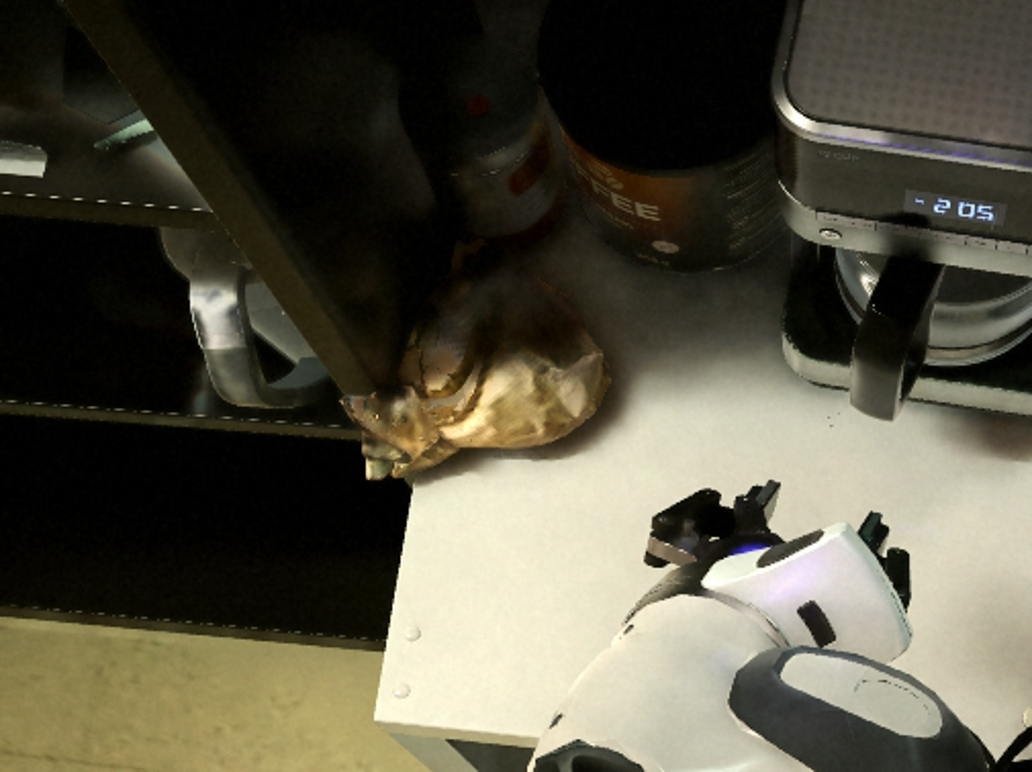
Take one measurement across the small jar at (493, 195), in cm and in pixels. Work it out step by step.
True span ≈ 8.5 cm
Edges: (441, 213), (563, 173)
Span in pixels = √((563 - 441)² + (213 - 173)²) = 128 px
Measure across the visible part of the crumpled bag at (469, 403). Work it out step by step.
True span ≈ 15.0 cm
Edges: (416, 473), (557, 290)
Span in pixels = √((557 - 416)² + (473 - 290)²) = 231 px
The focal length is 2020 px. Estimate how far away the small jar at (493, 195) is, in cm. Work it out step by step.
Depth = focal length × true span / span in pixels = 2020 × 8.5 / 128 = 134.1 cm
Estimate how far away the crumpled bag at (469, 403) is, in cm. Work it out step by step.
Depth = focal length × true span / span in pixels = 2020 × 15.0 / 231 = 131.2 cm
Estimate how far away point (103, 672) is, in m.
2.156
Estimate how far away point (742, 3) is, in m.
1.239
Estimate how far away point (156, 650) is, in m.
2.161
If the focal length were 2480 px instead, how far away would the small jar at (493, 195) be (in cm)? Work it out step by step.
Depth = focal length × true span / span in pixels = 2480 × 8.5 / 128 = 164.7 cm
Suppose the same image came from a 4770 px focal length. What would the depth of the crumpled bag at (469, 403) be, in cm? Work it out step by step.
Depth = focal length × true span / span in pixels = 4770 × 15.0 / 231 = 309.7 cm
